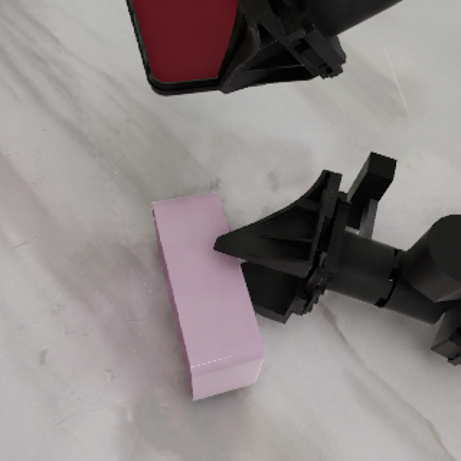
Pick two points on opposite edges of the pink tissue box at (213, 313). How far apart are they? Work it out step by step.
Actual size ~ 17.4 cm
Endpoints: (187, 196), (231, 388)
Size in pixels = sqrt((231 - 187)**2 + (388 - 196)**2) = 197 px
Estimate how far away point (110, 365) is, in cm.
56.7
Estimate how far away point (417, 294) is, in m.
0.503
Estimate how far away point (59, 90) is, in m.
0.729
